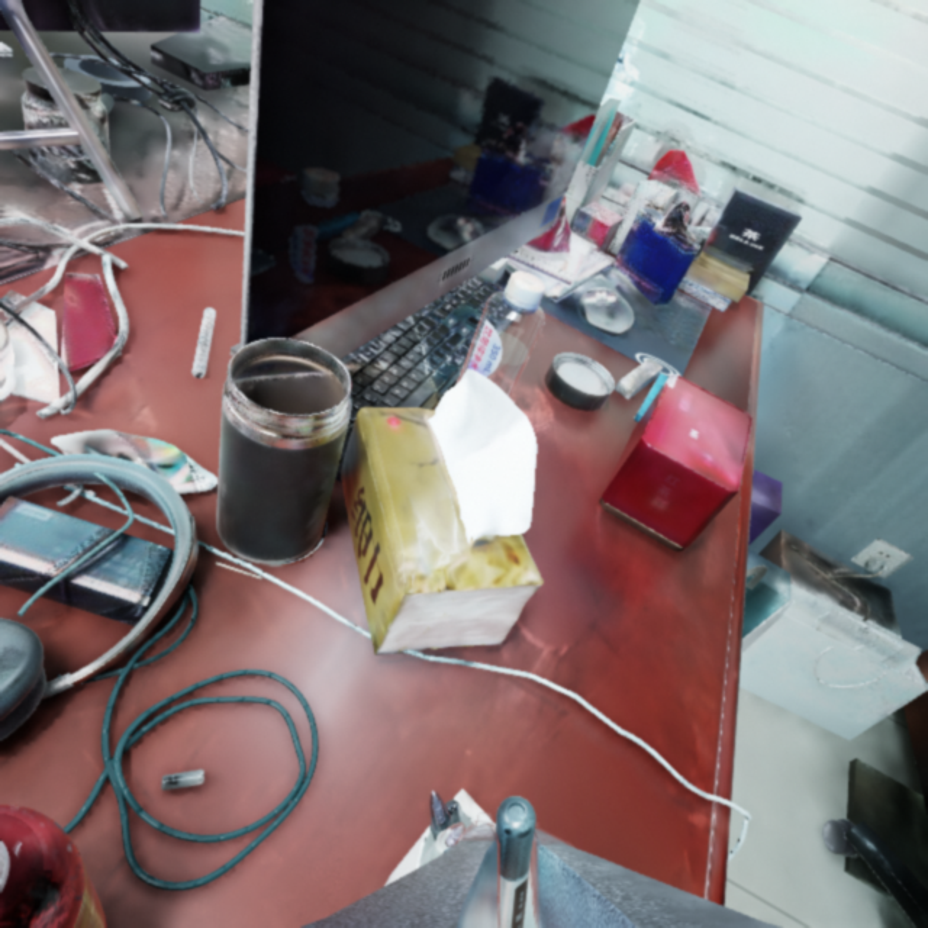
[request] Estimate how far the dark grey headphones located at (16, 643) sits to the left or right of the gripper tips.
(a) left 24.9 cm
(b) right 24.9 cm
[reply] a
[request] To get the tool pointing straight at the black thermos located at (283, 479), which way do I go and by how much?
(a) left 12.8 cm, up 8.6 cm
(b) left 12.8 cm, down 8.6 cm
(c) right 12.8 cm, down 8.6 cm
(d) right 12.8 cm, up 8.6 cm
[reply] a
[request] In the wrist camera image, what side-to-side and up-down translation aligns the tool tip with the gold tissue pack located at (392, 550)?
(a) left 5.8 cm, up 3.9 cm
(b) right 5.8 cm, up 3.9 cm
(c) left 5.8 cm, down 3.9 cm
(d) right 5.8 cm, down 3.9 cm
[reply] a
[request] How far does the hand have to reach forward to get level with the black thermos?
(a) 220.1 cm
(b) 105.7 cm
(c) 24.3 cm
(d) 50.7 cm
[reply] c
[request] I'd like the distance from the camera to the dark grey headphones.
(a) 32.7 cm
(b) 120.4 cm
(c) 62.8 cm
[reply] a
[request] Would the gripper still be short of the gold tissue pack located at (392, 550) after advancing 10 cm in the direction it points?
(a) Yes
(b) No
[reply] a
